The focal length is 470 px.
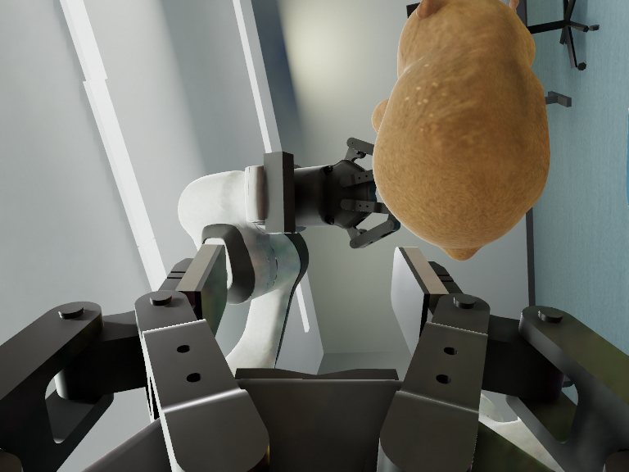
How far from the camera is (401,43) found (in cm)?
39.8

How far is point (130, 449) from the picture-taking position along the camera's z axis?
0.230 ft

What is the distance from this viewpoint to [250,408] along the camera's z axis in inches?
2.62

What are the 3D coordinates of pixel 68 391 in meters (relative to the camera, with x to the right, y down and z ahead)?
(-0.055, 0.035, 0.106)

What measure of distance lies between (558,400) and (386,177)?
0.26 m

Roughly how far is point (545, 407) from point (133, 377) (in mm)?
96

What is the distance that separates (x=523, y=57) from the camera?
0.35 m

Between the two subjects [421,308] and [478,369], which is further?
[421,308]

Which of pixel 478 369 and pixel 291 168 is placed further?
pixel 291 168

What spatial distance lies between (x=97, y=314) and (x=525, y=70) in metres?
0.35

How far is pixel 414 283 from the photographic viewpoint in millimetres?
130

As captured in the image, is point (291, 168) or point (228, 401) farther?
point (291, 168)

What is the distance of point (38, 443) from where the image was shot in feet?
0.29

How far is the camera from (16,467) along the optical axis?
0.07 metres

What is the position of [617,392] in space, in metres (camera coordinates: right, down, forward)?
(0.054, 0.028, 0.084)

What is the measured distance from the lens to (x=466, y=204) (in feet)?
1.09
